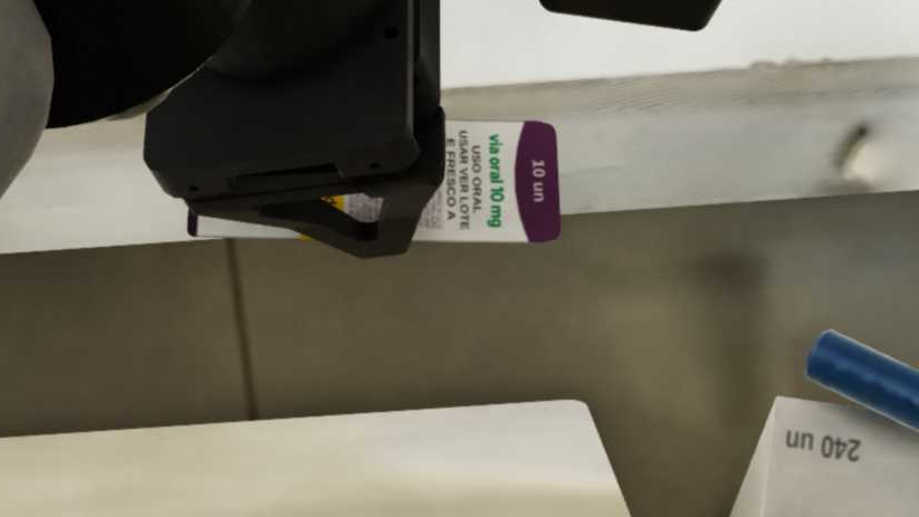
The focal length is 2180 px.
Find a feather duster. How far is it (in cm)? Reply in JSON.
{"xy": [861, 366], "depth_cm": 64.1}
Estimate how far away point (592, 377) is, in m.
0.768
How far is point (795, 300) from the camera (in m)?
0.786
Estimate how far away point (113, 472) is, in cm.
69.5
